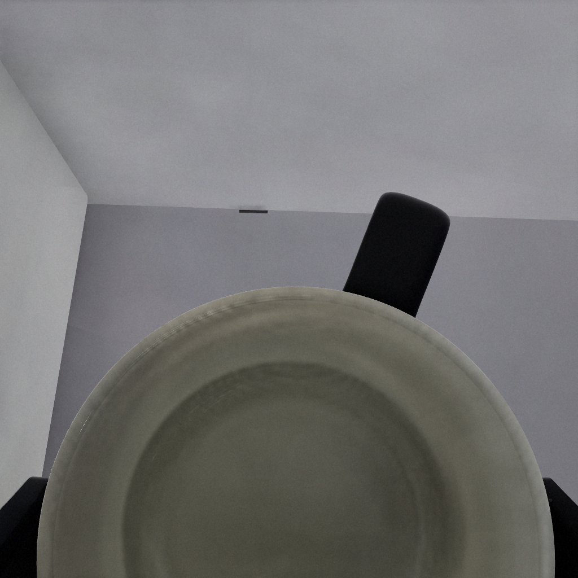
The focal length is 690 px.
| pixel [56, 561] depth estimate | 0.110 m |
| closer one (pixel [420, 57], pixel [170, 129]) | Pixel [420, 57] |
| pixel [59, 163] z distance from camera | 0.754 m |
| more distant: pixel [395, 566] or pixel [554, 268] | Pixel [554, 268] |
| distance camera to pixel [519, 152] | 0.705 m |
